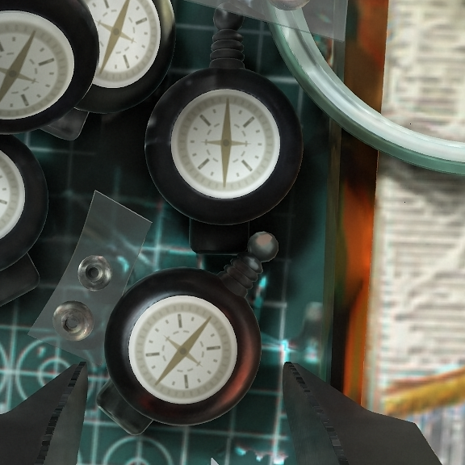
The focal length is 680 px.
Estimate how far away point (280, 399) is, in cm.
15.4
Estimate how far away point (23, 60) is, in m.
0.115
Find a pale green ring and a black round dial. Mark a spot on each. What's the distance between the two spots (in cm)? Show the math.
Pale green ring: at (434, 149), depth ≈ 12.2 cm
Black round dial: at (152, 363), depth ≈ 13.6 cm
Difference in the image plane ≈ 6.5 cm
Depth difference = 13.6 - 12.2 = 1.4 cm
Total distance = sqrt(difference in the image plane^2 + depth difference^2) = sqrt(6.5^2 + 1.4^2) = 6.6 cm
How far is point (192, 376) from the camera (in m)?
0.136
